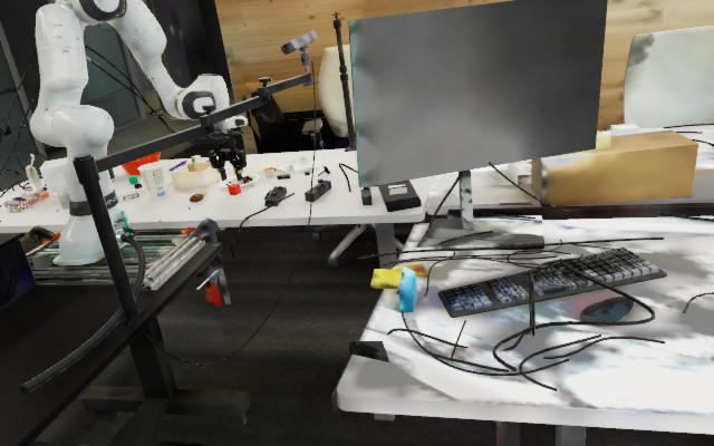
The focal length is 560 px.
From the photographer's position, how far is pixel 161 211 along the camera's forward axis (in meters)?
1.837

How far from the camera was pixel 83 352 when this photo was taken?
1.116m

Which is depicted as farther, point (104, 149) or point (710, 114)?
point (710, 114)

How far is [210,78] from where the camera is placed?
1734 millimetres

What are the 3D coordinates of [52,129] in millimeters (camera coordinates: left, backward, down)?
(776, -1425, -238)

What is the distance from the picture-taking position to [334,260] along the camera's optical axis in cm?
301.6

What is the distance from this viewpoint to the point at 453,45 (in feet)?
3.791

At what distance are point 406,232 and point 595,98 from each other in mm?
2172

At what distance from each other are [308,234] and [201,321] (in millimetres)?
1042

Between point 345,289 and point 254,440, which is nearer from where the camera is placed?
point 254,440

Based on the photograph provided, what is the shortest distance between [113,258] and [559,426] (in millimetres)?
1012

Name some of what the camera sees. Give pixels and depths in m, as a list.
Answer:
- screen (440, 119): 1.196 m
- light blue block (406, 287): 1.055 m
- patterned paper cup (148, 171): 1.923 m
- large carton (674, 164): 1.389 m

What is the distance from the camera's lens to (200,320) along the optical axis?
2698 mm

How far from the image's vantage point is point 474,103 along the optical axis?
1.200 meters

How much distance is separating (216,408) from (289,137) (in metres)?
2.197

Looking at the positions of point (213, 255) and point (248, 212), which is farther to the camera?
point (248, 212)

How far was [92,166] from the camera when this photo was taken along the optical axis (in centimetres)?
112.6

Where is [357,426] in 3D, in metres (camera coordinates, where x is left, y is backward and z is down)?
(-0.002, -1.899, 0.693)
